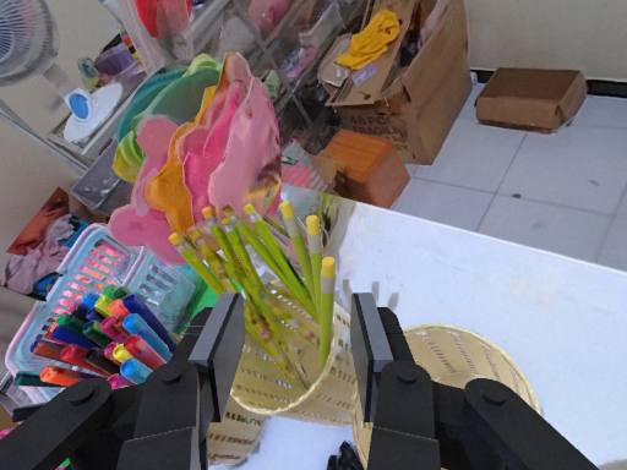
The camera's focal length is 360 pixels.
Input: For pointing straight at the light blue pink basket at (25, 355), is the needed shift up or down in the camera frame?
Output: down
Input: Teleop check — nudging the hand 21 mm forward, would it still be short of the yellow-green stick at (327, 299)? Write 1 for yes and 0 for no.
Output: 1
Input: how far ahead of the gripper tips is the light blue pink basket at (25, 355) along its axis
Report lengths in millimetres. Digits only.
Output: 184
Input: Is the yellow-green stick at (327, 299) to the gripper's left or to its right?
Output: right
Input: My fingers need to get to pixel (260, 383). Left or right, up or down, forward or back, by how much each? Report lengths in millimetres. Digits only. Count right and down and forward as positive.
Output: -32, 119, 96
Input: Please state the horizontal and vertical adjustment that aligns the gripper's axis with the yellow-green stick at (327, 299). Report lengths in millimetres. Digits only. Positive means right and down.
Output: 13, 20
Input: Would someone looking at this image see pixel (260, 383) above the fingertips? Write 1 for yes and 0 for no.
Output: 0
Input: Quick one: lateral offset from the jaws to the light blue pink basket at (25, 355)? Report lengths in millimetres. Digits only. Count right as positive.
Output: -280
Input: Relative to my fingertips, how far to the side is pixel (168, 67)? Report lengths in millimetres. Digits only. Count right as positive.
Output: -100
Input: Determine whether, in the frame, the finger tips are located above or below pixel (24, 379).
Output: above
